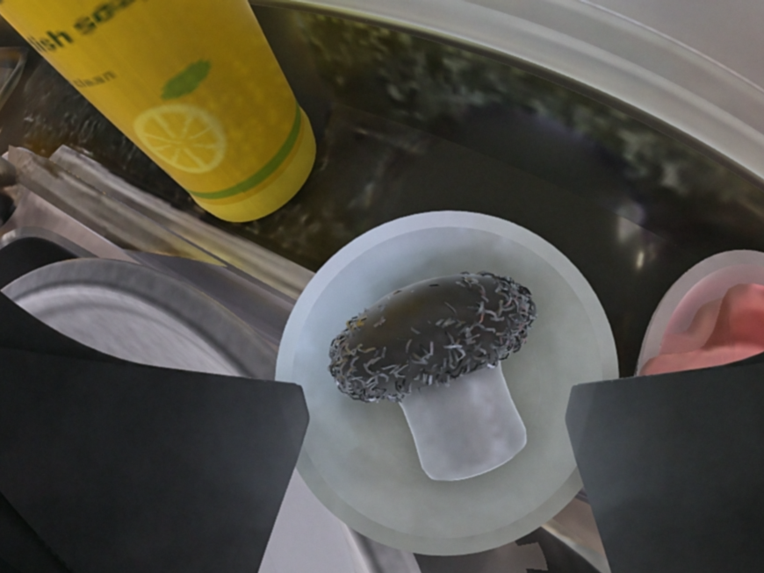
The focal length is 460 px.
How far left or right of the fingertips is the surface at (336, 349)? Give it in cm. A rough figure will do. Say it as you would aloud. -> three centimetres left
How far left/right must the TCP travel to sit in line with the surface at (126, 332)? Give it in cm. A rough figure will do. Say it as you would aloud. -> sixteen centimetres left
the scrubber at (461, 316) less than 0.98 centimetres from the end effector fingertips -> no
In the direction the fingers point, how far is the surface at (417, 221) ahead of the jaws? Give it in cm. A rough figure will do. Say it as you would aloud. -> four centimetres
